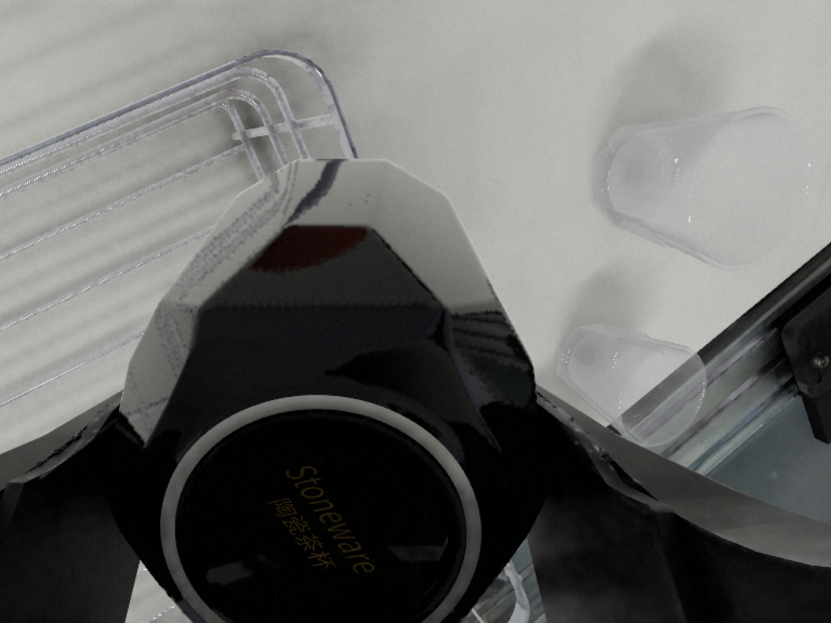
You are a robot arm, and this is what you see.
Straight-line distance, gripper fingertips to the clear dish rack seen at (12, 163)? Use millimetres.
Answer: 167 mm
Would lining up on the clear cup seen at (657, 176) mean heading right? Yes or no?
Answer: Yes
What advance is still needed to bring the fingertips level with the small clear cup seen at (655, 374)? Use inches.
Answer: 6.8 in
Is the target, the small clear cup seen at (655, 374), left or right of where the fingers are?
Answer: Right
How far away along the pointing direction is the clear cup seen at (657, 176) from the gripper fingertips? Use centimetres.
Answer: 21.2 cm
